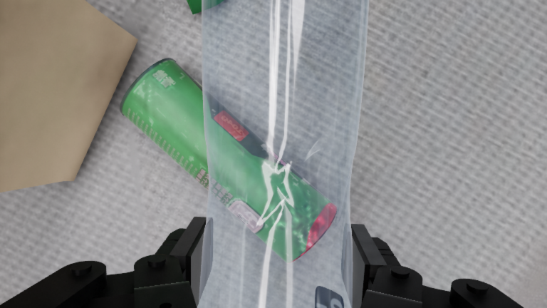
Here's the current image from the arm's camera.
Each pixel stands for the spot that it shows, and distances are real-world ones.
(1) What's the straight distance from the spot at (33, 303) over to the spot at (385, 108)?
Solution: Approx. 0.353 metres
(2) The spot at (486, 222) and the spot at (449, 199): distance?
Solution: Approx. 0.043 metres
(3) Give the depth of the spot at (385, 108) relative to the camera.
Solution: Approx. 0.392 metres
